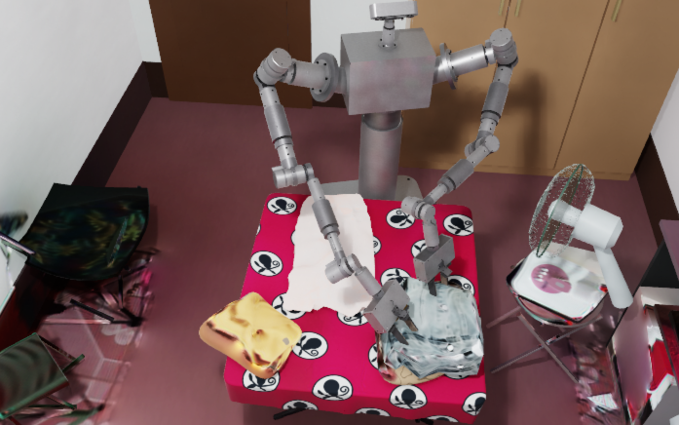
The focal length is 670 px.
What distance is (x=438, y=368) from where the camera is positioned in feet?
6.720

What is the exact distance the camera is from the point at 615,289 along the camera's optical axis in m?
2.316

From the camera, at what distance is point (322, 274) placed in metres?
2.351

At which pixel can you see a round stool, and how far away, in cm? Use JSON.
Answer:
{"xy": [546, 320], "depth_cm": 235.6}

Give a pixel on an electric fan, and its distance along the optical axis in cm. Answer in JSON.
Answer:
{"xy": [535, 279], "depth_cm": 244.3}

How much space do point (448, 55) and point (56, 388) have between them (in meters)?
1.783

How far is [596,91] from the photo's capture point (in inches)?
123.07

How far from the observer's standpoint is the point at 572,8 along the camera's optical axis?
111.90 inches

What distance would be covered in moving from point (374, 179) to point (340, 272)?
729 mm

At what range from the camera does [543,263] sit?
8.187ft

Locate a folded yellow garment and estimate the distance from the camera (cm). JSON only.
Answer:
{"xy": [246, 327], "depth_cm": 214.2}

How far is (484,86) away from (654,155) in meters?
0.961

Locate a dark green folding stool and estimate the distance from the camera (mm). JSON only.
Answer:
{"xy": [15, 366], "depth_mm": 2386}

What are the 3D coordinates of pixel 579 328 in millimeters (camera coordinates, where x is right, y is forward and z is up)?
(881, 2453, -425)

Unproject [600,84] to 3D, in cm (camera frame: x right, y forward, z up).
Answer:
(121.1, 309.8, 59.4)

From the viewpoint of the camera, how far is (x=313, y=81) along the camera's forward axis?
7.358ft

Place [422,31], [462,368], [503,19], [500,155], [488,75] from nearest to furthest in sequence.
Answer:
[462,368] < [422,31] < [503,19] < [488,75] < [500,155]

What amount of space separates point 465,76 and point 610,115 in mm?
743

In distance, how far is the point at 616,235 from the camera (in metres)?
2.138

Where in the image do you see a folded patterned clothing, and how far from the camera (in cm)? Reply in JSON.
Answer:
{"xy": [397, 377], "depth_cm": 205.1}

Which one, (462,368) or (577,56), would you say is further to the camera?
(577,56)

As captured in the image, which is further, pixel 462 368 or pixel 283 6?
pixel 283 6
